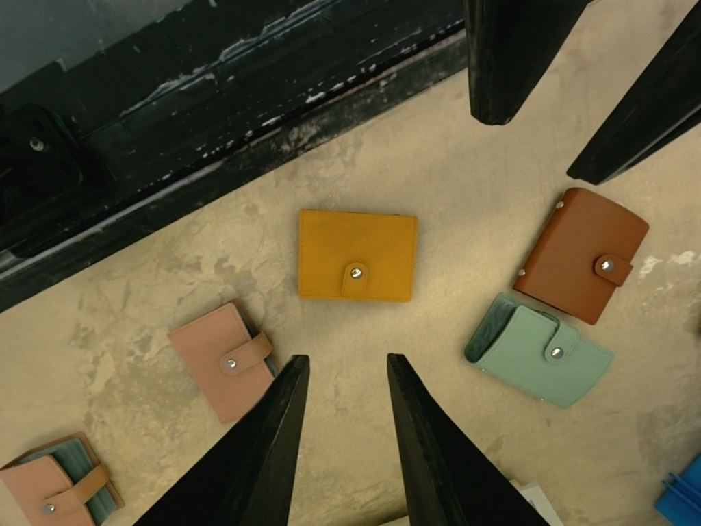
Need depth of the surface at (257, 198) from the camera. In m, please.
0.201 metres.
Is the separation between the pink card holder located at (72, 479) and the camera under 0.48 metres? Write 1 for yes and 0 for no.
1
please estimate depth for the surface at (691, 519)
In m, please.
0.216 metres.
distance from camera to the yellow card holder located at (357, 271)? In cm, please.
18.1 centimetres.
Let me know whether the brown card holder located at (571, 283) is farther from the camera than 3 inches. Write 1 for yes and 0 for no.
1
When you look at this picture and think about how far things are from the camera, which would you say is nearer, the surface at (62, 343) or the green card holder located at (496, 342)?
The green card holder located at (496, 342).
